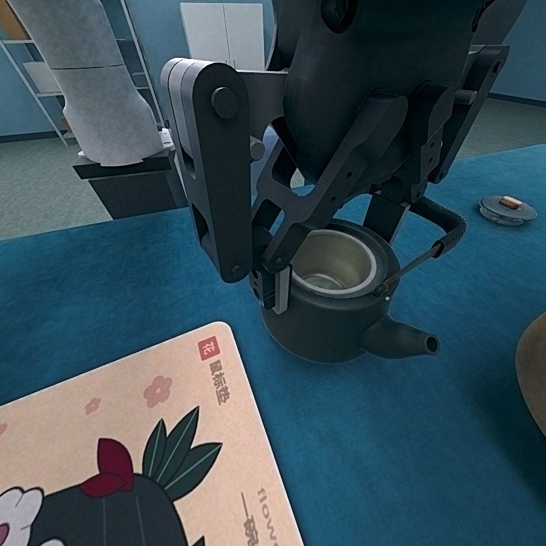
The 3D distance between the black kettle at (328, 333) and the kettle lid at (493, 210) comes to thirty-four centimetres.
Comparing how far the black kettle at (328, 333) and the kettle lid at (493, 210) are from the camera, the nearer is the black kettle.
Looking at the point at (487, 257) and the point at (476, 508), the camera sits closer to the point at (476, 508).
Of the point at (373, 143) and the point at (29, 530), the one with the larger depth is the point at (29, 530).
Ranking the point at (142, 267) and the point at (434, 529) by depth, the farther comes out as the point at (142, 267).
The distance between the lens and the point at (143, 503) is thirteen centimetres.
